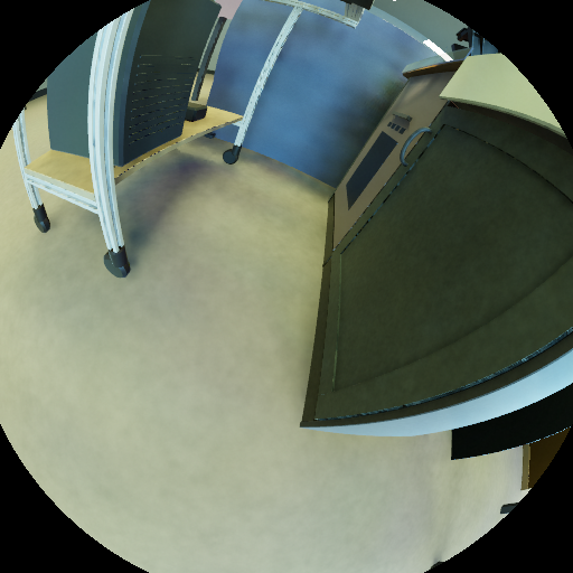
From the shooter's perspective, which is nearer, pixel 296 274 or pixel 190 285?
pixel 190 285

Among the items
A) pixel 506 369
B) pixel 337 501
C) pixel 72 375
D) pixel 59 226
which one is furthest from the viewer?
pixel 59 226

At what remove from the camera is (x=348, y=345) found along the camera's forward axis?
272mm

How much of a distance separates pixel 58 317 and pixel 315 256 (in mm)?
548

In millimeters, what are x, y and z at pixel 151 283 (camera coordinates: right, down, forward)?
(-228, -5, 322)

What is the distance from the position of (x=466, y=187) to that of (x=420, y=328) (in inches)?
5.94

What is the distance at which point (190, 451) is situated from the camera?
21.2cm

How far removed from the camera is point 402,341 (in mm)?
183

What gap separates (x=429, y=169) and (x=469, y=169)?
0.260 ft

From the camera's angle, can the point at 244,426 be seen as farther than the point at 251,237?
No

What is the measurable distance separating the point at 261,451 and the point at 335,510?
175 mm

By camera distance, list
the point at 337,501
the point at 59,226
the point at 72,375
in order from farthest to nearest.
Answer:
the point at 59,226
the point at 337,501
the point at 72,375

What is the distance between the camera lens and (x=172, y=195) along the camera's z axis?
0.455 metres

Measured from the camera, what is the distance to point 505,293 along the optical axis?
0.095 metres

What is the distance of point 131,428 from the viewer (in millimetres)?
195

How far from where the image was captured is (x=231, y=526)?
0.524ft

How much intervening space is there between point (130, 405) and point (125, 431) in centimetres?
3.8

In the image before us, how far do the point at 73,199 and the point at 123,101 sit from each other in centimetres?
14.5

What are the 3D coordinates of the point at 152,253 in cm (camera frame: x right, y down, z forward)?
(-24.9, -6.1, 35.3)

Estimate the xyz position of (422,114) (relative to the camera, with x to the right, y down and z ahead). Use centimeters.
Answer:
(25.0, -31.6, 25.8)

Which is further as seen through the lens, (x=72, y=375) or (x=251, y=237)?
(x=251, y=237)

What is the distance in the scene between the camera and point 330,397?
0.815 feet

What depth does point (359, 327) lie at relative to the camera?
26.5 centimetres
